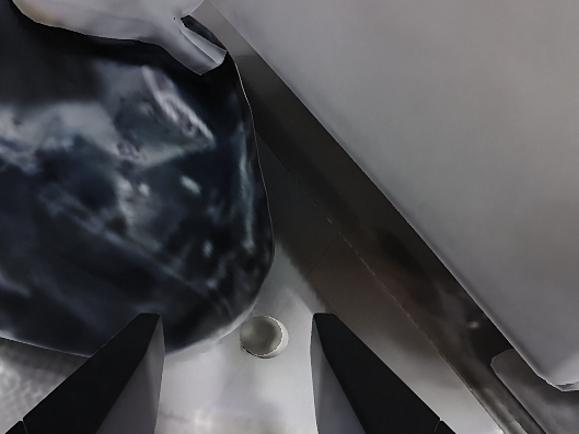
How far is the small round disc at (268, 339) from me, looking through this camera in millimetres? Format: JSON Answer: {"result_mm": 157}
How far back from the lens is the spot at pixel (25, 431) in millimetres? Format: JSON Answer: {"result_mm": 61}
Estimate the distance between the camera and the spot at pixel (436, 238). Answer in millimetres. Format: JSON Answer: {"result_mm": 109}
